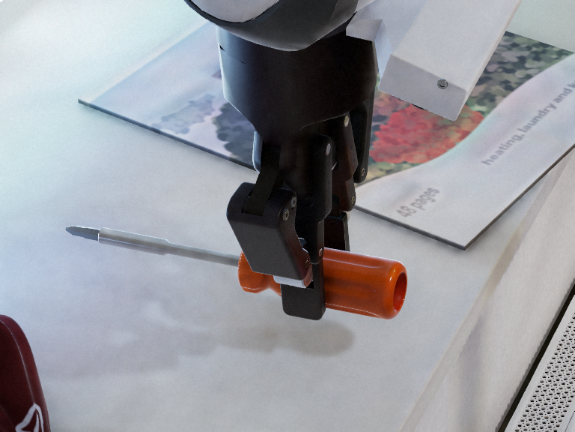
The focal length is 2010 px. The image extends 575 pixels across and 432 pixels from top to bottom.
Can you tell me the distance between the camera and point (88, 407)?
39.68 inches

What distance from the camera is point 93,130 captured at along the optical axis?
1219 mm

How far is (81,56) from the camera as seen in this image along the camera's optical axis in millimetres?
1292

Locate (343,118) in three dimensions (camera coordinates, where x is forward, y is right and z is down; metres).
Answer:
(0.977, 0.027, -0.048)

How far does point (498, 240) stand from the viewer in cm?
111.9

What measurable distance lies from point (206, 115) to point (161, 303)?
0.597 feet

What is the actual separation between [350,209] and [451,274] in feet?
0.323

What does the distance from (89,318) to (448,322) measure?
19.0 centimetres

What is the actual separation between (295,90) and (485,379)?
0.348 metres

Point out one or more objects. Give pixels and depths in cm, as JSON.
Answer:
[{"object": "orange screwdriver", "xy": [364, 280], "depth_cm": 100.7}]

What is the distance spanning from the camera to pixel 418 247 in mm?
1114

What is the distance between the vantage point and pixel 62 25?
1325 mm

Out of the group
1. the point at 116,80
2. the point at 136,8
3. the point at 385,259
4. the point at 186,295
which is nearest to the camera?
the point at 385,259

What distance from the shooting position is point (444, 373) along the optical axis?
104.6cm

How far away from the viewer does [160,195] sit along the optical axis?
116.1 cm

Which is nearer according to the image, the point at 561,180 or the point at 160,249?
the point at 160,249

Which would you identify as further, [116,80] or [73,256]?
[116,80]

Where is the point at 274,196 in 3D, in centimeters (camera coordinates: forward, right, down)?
(93.6, -0.6, -0.9)
